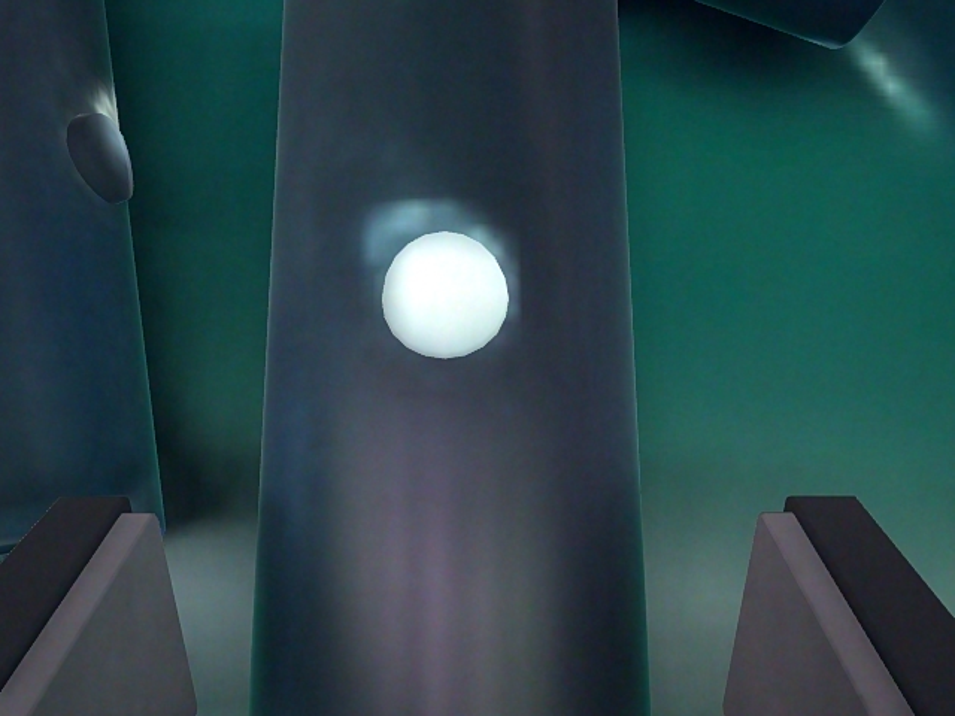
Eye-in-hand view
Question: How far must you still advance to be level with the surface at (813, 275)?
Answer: The surface at (813, 275): 7.1 cm.

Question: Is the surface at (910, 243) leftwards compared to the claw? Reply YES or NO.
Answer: NO.

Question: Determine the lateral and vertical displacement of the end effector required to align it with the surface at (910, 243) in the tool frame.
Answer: Shift 8.0 cm to the right and 1.6 cm up.

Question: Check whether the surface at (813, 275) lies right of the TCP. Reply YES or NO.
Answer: YES.

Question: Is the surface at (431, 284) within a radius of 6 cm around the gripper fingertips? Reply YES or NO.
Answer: YES.

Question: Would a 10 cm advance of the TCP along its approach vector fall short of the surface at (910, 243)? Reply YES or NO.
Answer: NO.

